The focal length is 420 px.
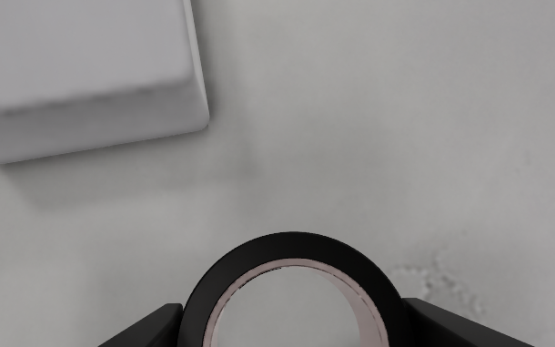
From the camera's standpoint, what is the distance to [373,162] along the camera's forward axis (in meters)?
0.206

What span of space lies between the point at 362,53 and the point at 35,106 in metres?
0.152

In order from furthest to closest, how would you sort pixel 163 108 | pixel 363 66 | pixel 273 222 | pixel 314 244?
pixel 363 66, pixel 273 222, pixel 163 108, pixel 314 244

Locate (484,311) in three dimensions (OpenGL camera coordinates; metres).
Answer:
(0.093, -0.062, -0.194)

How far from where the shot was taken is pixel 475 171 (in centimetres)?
20.8

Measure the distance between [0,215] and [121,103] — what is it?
3.53 inches

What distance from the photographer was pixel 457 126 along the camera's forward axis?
0.213 meters

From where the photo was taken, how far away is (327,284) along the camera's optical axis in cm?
19.2

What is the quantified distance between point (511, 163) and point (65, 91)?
200 millimetres

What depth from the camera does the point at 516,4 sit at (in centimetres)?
22.9

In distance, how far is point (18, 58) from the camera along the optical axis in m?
0.150

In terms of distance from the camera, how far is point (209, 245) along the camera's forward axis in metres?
0.193

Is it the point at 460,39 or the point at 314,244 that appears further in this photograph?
the point at 460,39

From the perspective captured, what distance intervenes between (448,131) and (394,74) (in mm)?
39

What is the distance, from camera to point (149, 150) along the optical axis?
0.201m

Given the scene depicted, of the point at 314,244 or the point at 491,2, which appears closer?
the point at 314,244

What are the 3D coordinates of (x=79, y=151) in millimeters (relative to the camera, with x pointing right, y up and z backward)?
(-95, 10, -199)
